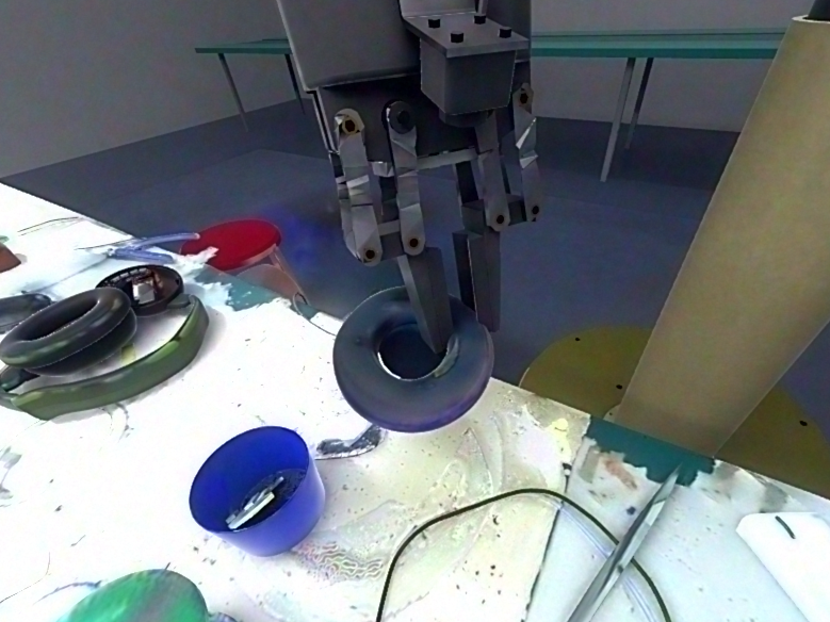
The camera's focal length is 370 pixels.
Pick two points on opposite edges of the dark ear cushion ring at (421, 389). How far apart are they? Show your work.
Real size: about 8.2 cm
Edges: (332, 346), (491, 374)
Size in the image = sqrt((491 - 332)^2 + (374 - 346)^2) = 161 px
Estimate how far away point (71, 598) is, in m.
0.213
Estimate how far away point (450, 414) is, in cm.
16.6
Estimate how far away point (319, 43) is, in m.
0.121
